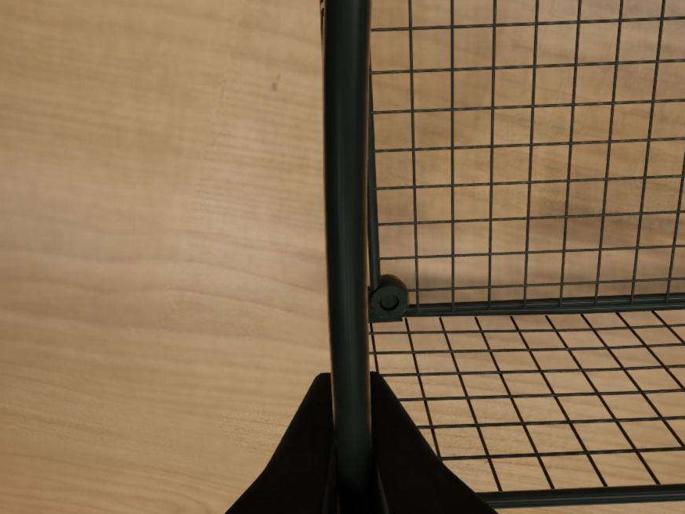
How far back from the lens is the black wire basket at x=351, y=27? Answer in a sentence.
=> The black wire basket at x=351, y=27 lies at roughly 6.0 centimetres from the camera.
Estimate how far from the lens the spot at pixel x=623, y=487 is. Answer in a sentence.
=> The distance between the camera and the spot at pixel x=623, y=487 comes out to 16.5 centimetres.
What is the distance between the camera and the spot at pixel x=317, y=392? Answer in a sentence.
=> The camera sees the spot at pixel x=317, y=392 at a depth of 10.5 centimetres.
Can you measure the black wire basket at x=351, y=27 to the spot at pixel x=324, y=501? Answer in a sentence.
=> The spot at pixel x=324, y=501 lies at a distance from the black wire basket at x=351, y=27 of about 4.9 centimetres.
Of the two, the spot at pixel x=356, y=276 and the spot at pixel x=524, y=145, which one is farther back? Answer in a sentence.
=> Looking at the spot at pixel x=356, y=276 and the spot at pixel x=524, y=145, the one further back is the spot at pixel x=524, y=145.
